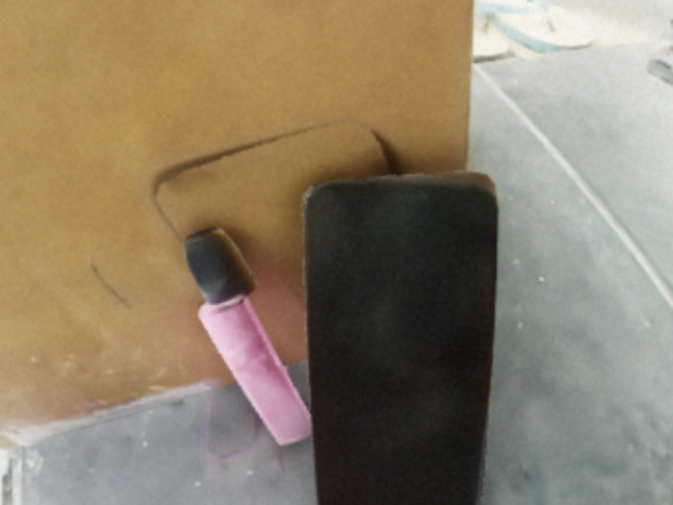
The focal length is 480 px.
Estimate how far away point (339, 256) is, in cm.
15.9
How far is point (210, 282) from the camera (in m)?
0.16
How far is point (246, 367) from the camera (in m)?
0.18
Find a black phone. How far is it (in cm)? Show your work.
Pixel: (363, 313)
Endpoints: (307, 358), (492, 352)
Apparent size = √((492 - 307)² + (358 - 352)²) = 185 px
Real size ≈ 6.7 cm
Depth = focal length · real size / apparent size = 480 · 6.7 / 185 = 17.4 cm
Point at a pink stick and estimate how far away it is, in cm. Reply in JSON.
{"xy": [214, 246], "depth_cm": 15.5}
